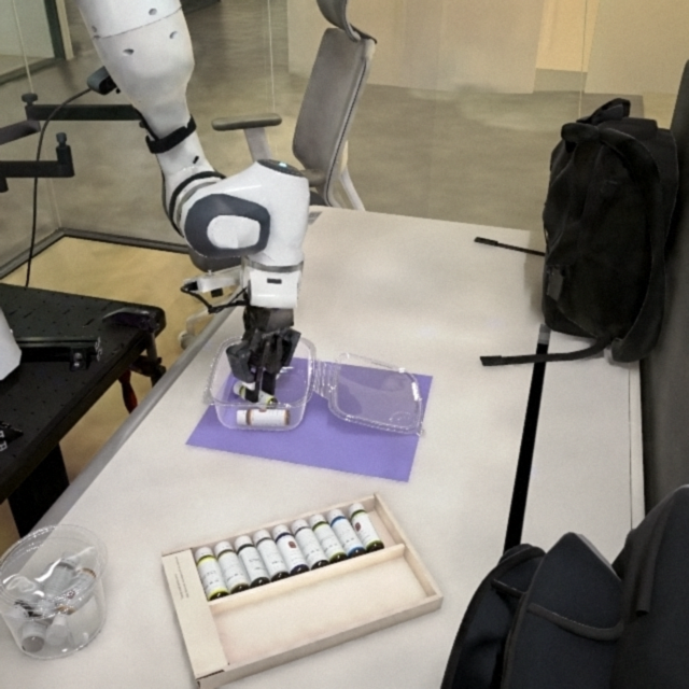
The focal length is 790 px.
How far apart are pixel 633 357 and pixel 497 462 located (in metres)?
0.334

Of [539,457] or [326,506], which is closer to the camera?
[326,506]

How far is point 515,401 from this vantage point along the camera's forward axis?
4.076ft

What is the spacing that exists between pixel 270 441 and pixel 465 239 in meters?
0.792

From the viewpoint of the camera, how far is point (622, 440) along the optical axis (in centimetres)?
116.0

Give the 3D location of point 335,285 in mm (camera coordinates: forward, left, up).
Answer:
(1559, 18, 116)

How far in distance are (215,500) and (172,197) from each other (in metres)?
0.412

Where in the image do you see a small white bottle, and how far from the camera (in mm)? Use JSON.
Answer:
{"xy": [247, 551], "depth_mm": 943}

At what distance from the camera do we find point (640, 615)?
14.35 inches

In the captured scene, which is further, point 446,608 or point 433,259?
point 433,259

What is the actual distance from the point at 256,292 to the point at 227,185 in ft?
0.469

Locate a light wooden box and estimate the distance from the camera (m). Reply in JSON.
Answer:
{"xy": [311, 605], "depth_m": 0.908}

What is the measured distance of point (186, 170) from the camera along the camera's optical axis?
1.088 meters

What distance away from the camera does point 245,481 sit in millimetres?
1085

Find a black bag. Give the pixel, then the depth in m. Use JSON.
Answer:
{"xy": [621, 275], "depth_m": 1.270}

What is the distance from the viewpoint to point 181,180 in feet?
3.554

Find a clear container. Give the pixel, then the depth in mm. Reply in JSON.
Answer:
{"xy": [402, 410], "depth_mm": 1197}

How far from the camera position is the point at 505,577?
1.650 feet

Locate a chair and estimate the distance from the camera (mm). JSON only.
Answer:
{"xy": [325, 101], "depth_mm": 2509}

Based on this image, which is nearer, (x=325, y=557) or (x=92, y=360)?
(x=325, y=557)

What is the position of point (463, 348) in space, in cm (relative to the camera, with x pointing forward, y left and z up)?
(137.0, -20.7, -0.7)

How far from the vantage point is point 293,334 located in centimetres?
119.7
